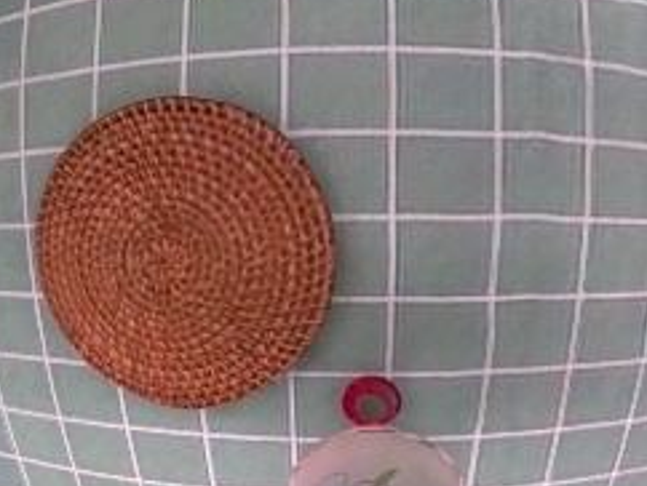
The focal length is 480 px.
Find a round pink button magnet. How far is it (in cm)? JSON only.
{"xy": [359, 393], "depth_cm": 22.8}
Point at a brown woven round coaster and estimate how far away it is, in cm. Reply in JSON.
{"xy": [241, 238], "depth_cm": 20.8}
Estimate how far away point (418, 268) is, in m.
0.218
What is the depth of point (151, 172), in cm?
20.2
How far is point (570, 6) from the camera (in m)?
0.192
